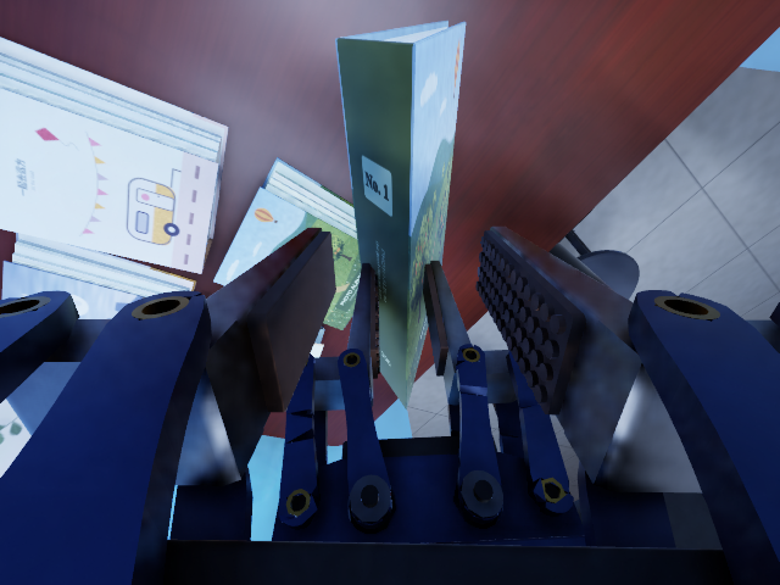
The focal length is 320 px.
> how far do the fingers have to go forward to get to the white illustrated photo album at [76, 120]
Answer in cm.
~21.1 cm
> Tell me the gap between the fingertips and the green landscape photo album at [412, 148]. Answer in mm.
~33 mm
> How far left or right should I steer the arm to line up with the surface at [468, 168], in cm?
Right: 8.2 cm
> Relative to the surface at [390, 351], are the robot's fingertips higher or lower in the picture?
Higher
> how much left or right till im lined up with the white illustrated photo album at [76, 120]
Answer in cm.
Left: 28.2 cm
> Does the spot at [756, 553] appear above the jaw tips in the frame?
No
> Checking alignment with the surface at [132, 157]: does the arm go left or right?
Left
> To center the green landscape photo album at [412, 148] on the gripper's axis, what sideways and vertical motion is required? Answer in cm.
Right: 0.2 cm, up: 3.3 cm
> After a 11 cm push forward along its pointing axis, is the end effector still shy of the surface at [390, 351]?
No
